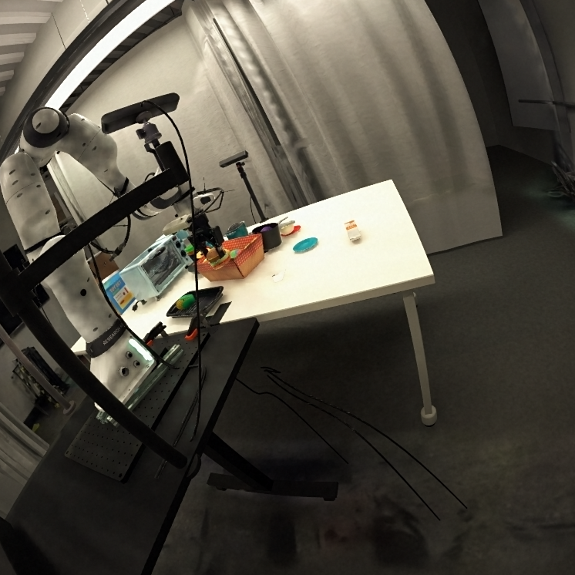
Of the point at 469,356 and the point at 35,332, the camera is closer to the point at 35,332.
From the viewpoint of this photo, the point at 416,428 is 105 centimeters away.
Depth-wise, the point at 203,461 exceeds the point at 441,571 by 82 centimeters.
